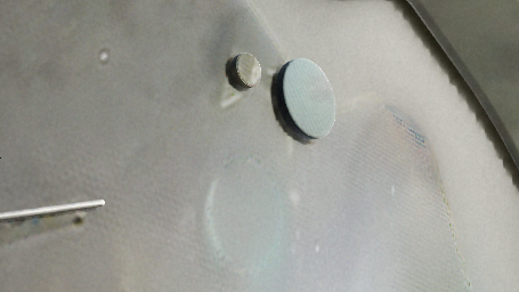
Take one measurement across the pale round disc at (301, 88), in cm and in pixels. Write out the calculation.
Real size ≈ 2.1 cm
Opposite edges: (292, 59), (318, 137)
Size in the image = √((318 − 292)² + (137 − 59)²) = 82 px
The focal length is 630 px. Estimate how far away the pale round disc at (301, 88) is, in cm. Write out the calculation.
Distance from the camera = focal length × real size ÷ size in the image = 630 × 2.1 ÷ 82 = 16.1 cm
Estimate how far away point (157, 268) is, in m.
0.12
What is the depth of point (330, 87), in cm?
16.7
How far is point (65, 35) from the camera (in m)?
0.11
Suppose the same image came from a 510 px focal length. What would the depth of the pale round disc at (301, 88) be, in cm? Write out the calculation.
Distance from the camera = focal length × real size ÷ size in the image = 510 × 2.1 ÷ 82 = 13.1 cm
